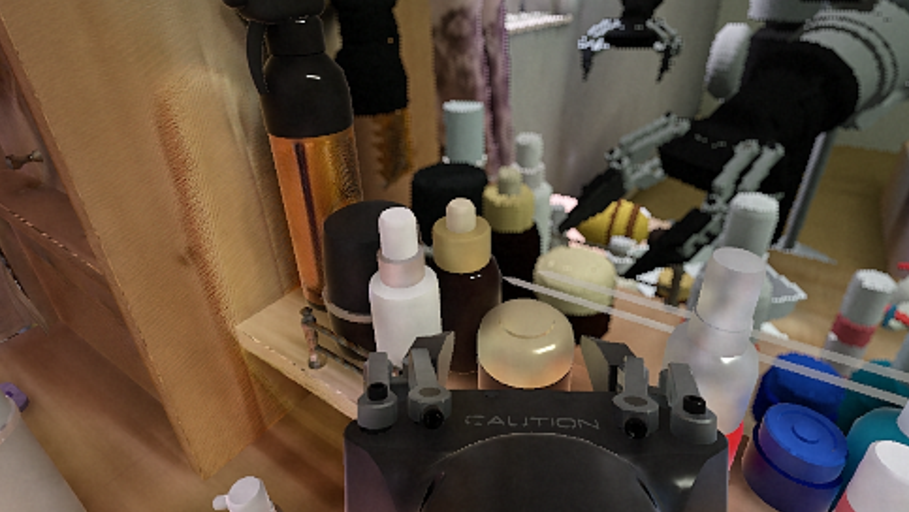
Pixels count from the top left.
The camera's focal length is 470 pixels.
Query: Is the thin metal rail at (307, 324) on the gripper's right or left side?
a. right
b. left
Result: b.
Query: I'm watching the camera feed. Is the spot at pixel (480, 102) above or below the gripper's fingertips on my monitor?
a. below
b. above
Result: b.
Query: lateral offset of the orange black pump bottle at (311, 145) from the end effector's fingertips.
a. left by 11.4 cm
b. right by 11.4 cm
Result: a.
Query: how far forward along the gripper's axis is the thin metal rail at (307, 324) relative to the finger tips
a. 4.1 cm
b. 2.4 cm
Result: b.
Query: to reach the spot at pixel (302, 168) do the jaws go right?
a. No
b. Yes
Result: a.
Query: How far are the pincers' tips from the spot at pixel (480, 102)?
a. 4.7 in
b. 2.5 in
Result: a.
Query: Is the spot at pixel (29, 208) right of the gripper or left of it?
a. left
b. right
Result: a.
